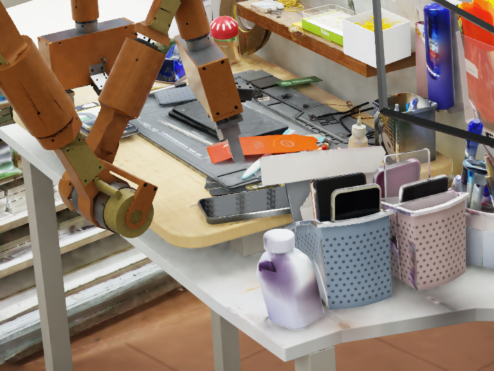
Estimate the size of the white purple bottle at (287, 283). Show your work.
Actual size ~ 10.3 cm
Opposite edges: (281, 253), (298, 329)
Size in the image = sqrt((298 - 281)**2 + (329 - 253)**2) = 78 px
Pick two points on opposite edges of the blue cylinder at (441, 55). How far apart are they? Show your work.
Actual size ~ 4.0 cm
Opposite edges: (425, 56), (452, 55)
Size in the image = sqrt((452 - 425)**2 + (56 - 55)**2) = 27 px
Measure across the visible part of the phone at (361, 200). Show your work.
Actual size ~ 7.1 cm
Opposite edges: (330, 206), (381, 197)
Size in the image = sqrt((381 - 330)**2 + (206 - 197)**2) = 52 px
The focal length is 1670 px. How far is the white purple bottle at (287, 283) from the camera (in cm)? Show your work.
Depth = focal length * actual size / size in the image = 1670 * 10.3 / 78 = 220.5 cm
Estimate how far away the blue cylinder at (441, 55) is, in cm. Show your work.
Depth = focal length * actual size / size in the image = 1670 * 4.0 / 27 = 247.4 cm
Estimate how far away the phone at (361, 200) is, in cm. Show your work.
Depth = focal length * actual size / size in the image = 1670 * 7.1 / 52 = 228.0 cm
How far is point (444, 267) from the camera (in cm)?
229.1
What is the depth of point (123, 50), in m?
2.227
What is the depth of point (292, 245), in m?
2.206
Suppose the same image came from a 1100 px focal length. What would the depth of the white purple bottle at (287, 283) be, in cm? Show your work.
Depth = focal length * actual size / size in the image = 1100 * 10.3 / 78 = 145.3 cm
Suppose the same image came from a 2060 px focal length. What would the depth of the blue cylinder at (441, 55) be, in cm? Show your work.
Depth = focal length * actual size / size in the image = 2060 * 4.0 / 27 = 305.2 cm
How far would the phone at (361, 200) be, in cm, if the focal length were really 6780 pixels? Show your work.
Depth = focal length * actual size / size in the image = 6780 * 7.1 / 52 = 925.7 cm
